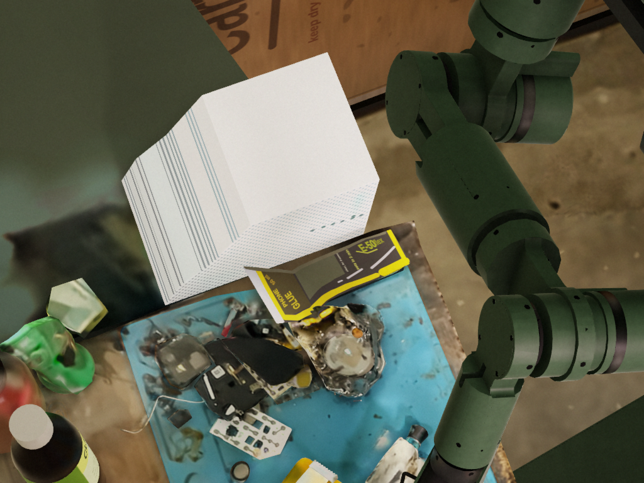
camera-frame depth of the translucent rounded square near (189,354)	5.4 feet
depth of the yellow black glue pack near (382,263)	5.4 feet
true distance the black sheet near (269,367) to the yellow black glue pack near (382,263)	0.4 feet
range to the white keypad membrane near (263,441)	5.3 feet
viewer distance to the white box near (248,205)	5.2 feet
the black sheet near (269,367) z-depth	5.3 feet
